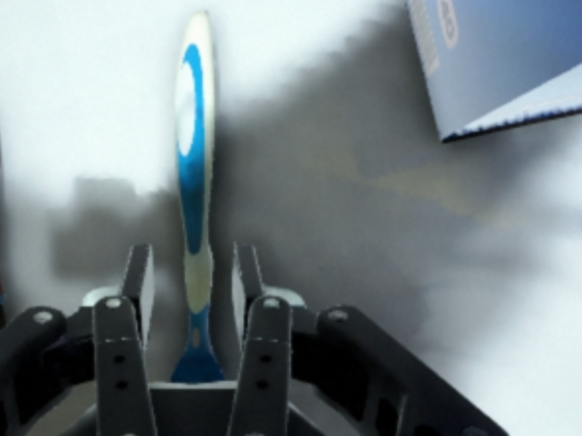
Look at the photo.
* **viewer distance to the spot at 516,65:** 131 mm
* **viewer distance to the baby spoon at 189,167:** 216 mm
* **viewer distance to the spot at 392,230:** 227 mm
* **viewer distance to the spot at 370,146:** 227 mm
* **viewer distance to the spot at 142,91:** 229 mm
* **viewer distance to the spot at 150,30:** 229 mm
